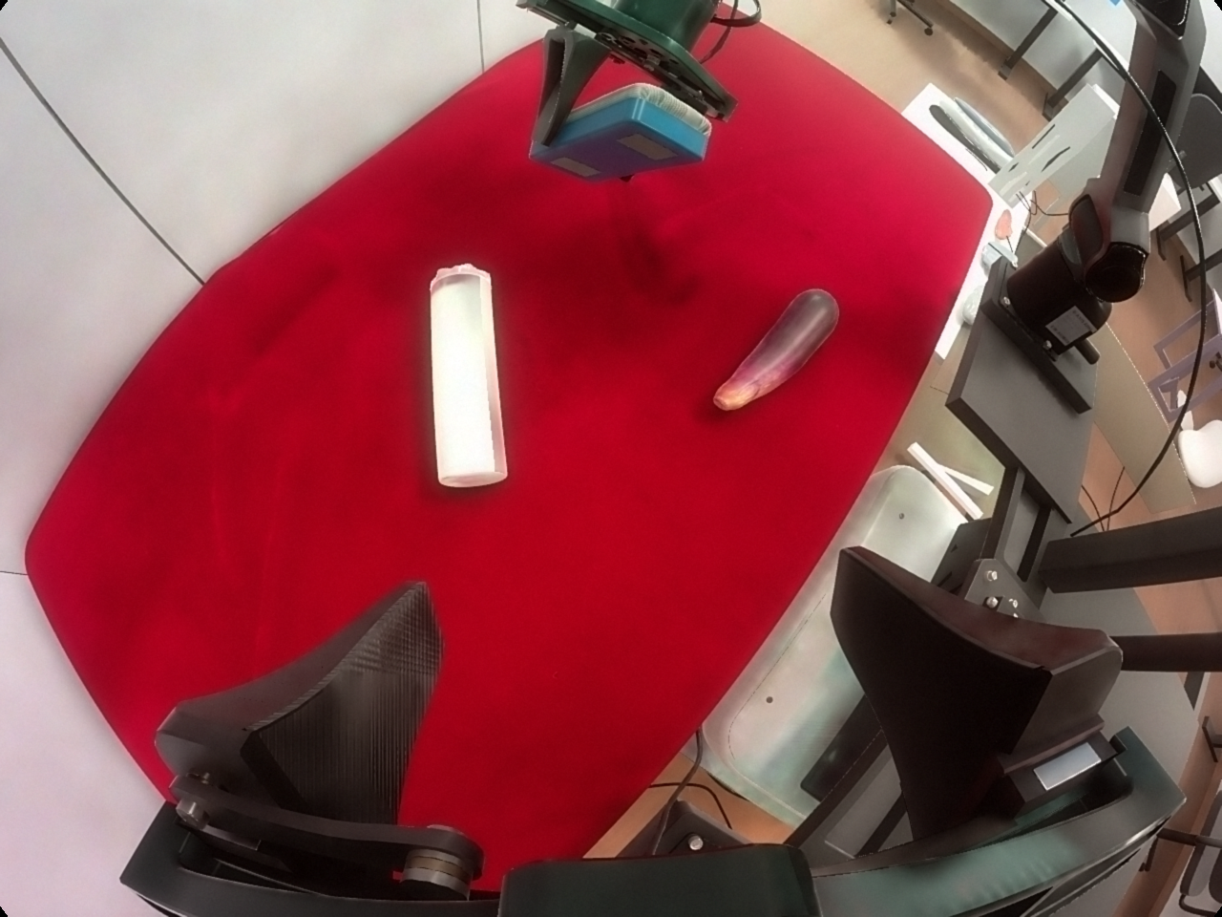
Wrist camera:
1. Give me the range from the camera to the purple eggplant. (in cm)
39.1 centimeters
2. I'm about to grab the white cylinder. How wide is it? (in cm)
4.7 centimeters
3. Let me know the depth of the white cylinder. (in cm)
33.9 centimeters
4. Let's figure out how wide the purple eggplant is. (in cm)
3.9 centimeters
